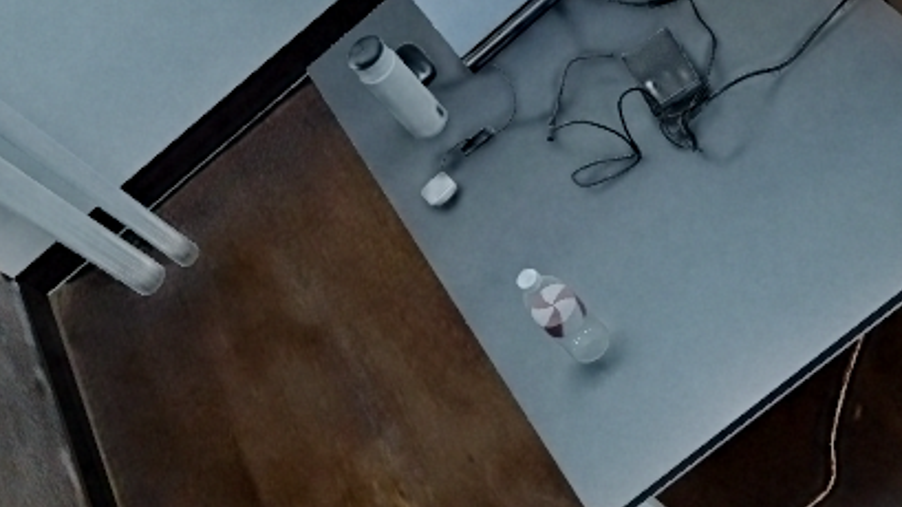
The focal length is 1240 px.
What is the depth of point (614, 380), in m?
1.839
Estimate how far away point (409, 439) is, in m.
2.973
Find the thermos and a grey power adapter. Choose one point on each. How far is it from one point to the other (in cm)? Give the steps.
Thermos: pixel (409, 106), depth ~ 212.8 cm
Grey power adapter: pixel (660, 62), depth ~ 200.5 cm
Difference across the image ~ 42.6 cm
Depth difference = 212.8 - 200.5 = 12.3 cm
Straight-line distance = sqrt(difference across the image**2 + depth difference**2) = sqrt(42.6**2 + 12.3**2) = 44.3 cm
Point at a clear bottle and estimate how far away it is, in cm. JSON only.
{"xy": [570, 331], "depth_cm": 177.9}
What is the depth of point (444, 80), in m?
2.254
